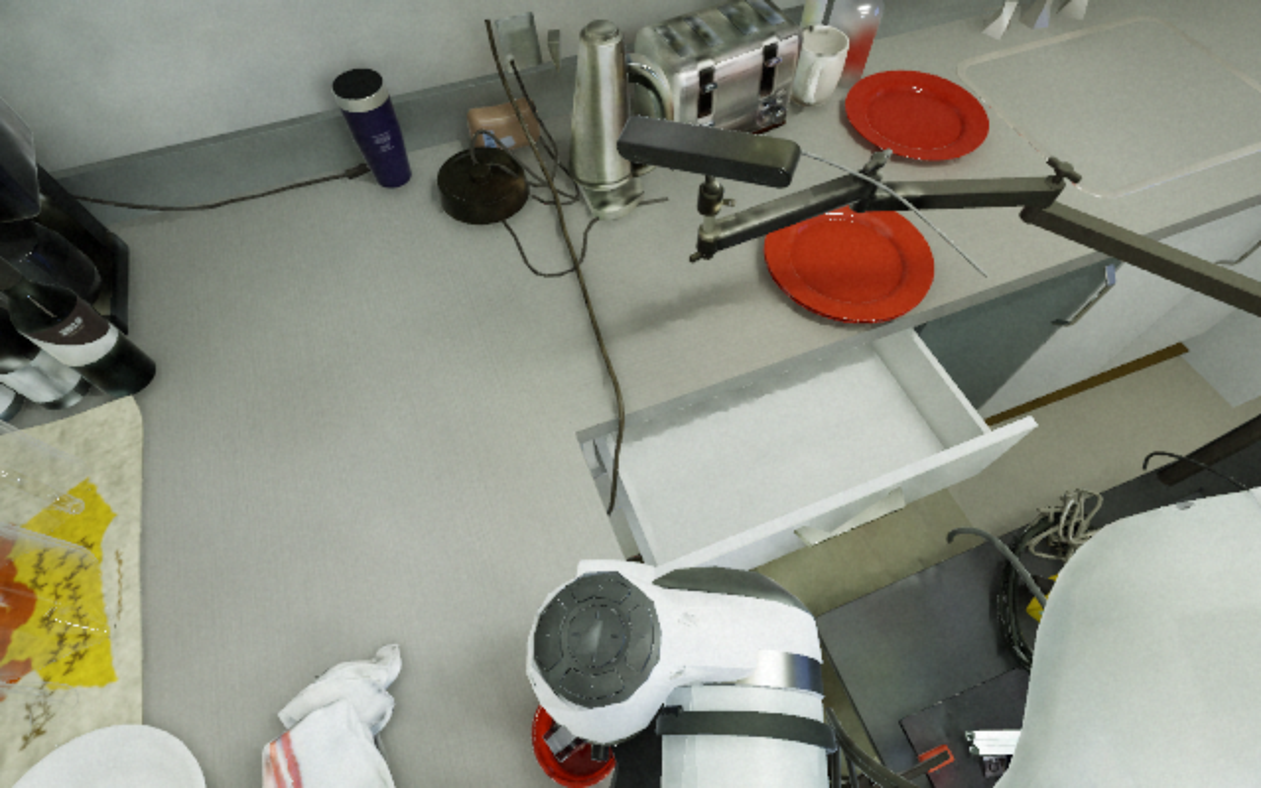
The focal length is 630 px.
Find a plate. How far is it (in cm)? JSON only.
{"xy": [952, 121], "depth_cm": 119.3}
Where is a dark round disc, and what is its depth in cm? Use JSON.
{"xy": [465, 192], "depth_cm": 104.4}
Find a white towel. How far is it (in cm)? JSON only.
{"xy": [343, 712], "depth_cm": 64.0}
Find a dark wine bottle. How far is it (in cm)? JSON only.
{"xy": [69, 320], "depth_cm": 76.5}
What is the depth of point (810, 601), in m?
1.616
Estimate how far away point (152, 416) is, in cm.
87.0
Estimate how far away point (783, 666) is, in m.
0.357
